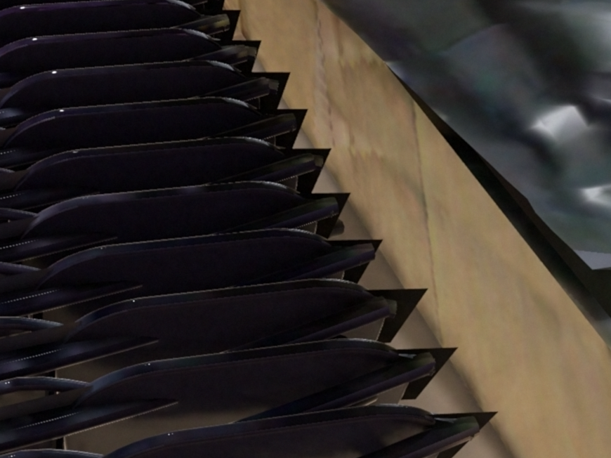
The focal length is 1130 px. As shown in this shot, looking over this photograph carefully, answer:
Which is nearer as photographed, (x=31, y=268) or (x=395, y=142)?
(x=31, y=268)

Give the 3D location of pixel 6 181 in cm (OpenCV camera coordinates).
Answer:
(-5.2, -0.8, 19.6)

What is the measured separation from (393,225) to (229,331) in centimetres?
6.5

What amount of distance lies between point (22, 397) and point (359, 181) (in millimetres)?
86

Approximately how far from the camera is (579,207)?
17.8 cm

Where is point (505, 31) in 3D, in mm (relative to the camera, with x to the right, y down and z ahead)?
(37, -37, 212)

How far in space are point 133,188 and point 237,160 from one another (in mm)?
20

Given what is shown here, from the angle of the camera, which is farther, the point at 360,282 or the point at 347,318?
the point at 360,282

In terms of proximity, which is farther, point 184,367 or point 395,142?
point 395,142

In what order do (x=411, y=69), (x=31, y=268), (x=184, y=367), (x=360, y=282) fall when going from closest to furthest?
(x=184, y=367) < (x=31, y=268) < (x=411, y=69) < (x=360, y=282)

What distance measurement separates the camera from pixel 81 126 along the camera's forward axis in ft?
0.68

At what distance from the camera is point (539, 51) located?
8.11 inches

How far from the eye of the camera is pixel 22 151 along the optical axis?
0.678 feet

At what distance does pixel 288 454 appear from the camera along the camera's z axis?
6.31 inches

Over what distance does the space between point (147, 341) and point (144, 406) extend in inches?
0.55

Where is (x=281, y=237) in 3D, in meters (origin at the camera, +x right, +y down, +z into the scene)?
(-0.004, 0.001, 0.182)

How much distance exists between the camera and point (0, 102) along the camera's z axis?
0.707 ft

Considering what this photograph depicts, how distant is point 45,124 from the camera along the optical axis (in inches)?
8.02

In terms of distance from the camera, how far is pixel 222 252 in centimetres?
18.2

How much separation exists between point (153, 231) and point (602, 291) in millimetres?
76

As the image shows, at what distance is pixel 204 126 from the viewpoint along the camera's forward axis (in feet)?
0.70

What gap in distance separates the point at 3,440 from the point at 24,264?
1.77 inches

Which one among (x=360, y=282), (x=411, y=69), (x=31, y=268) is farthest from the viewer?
(x=360, y=282)
